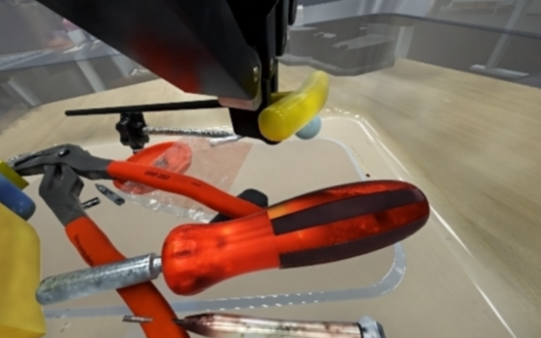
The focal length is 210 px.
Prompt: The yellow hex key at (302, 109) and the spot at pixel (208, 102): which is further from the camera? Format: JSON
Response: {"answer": "spot at pixel (208, 102)"}

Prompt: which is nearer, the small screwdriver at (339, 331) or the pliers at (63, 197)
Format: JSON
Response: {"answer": "small screwdriver"}

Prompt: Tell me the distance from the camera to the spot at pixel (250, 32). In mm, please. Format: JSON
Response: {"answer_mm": 93}

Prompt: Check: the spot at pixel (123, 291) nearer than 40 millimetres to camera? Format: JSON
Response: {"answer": false}

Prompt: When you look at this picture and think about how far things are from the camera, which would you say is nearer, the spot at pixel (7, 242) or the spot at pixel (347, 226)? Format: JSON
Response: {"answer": "spot at pixel (347, 226)"}

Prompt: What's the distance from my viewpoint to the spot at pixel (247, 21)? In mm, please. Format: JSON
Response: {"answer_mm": 79}

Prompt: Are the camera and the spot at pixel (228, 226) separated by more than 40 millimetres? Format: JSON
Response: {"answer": true}

